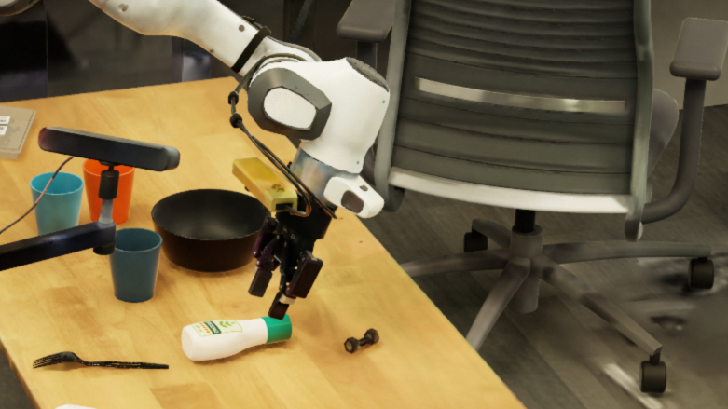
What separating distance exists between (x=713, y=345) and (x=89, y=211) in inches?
66.93

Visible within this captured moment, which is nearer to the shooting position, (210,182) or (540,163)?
(210,182)

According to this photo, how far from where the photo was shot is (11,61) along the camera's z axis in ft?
18.37

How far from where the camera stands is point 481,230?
5699mm

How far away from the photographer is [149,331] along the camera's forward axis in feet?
12.78

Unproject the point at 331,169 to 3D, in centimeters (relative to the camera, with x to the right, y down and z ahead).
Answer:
(-4.3, -4.6, 375.4)

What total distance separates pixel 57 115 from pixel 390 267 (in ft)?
2.38

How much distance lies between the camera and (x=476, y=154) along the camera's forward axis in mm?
5080

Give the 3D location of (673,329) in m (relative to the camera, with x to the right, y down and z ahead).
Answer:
(0.600, 0.242, 5.577)

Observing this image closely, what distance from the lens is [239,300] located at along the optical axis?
3990 mm

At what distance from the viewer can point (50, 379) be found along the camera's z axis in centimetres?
376.0

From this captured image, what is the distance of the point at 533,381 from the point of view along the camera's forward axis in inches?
211.14

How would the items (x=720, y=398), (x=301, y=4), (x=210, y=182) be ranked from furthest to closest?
(x=301, y=4) > (x=720, y=398) > (x=210, y=182)

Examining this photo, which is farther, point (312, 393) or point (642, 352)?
point (642, 352)

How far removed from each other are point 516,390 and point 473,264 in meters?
0.28

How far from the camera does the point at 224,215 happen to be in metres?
4.16

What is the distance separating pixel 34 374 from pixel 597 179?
1563 millimetres

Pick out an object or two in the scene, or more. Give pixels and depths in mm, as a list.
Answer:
- chair [495,105]: 5063 mm
- black fork [66,354]: 3792 mm
- white bottle [238,336]: 3820 mm
- dark blue cup [140,246]: 3999 mm
